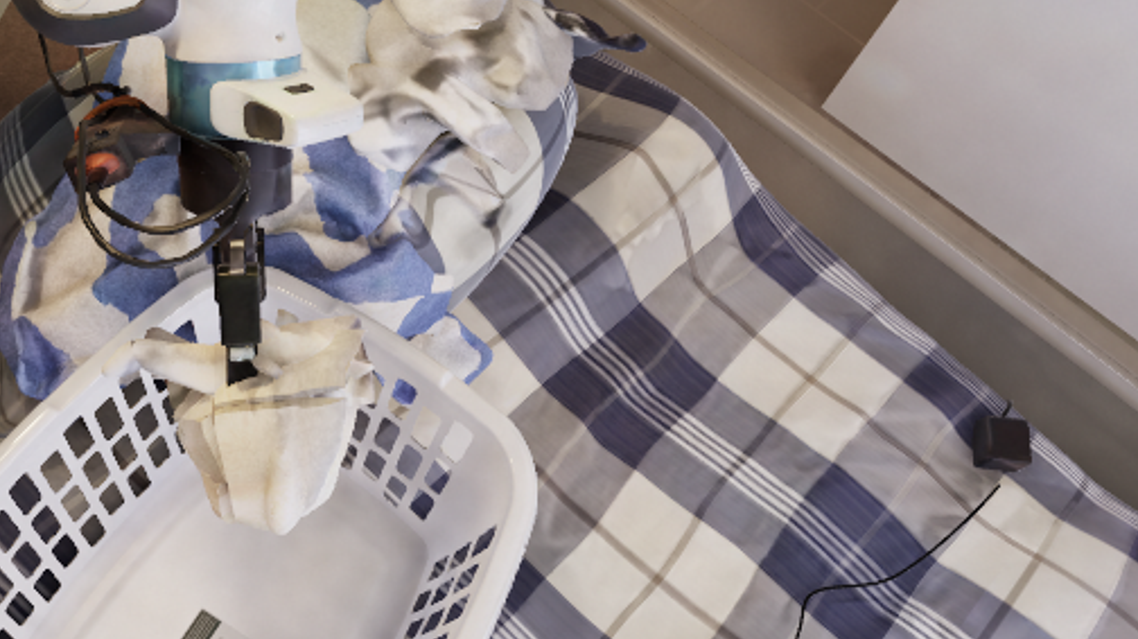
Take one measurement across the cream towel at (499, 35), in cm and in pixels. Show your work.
Actual size ≈ 21.1 cm
Opposite edges: (377, 8), (573, 52)
Apparent size = √((573 − 377)² + (52 − 8)²) = 201 px
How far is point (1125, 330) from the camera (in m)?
1.857
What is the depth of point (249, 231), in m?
0.752
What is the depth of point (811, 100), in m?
2.041
